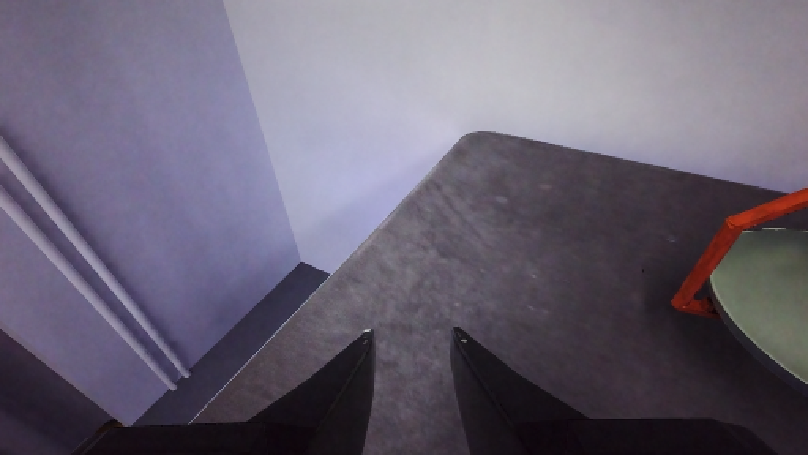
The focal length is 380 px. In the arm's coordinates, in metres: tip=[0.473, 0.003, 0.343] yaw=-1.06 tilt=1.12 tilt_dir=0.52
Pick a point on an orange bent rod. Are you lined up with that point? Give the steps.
Orange bent rod: pixel (789, 206)
Where the gripper would land, going straight down: below the image
Offset right in the image ~ 0.248 m
Offset up in the image ~ 0.121 m
Image right, in the arm's axes = (cos(yaw), sin(yaw)) = (cos(-1.06), sin(-1.06)) = (0.489, -0.872)
Image up, in the arm's axes = (-sin(yaw), cos(yaw)) = (0.872, 0.489)
Move = offset right * image right + offset up * image up = 0.248 * (0.489, -0.872) + 0.121 * (0.872, 0.489) = (0.227, -0.157) m
Target = tip + move = (0.473, 0.003) + (0.227, -0.157) = (0.700, -0.154) m
Distance to move = sqrt(0.227**2 + (-0.157)**2) = 0.276 m
Lined up (within 0.02 m)? 0.276 >= 0.02, so no
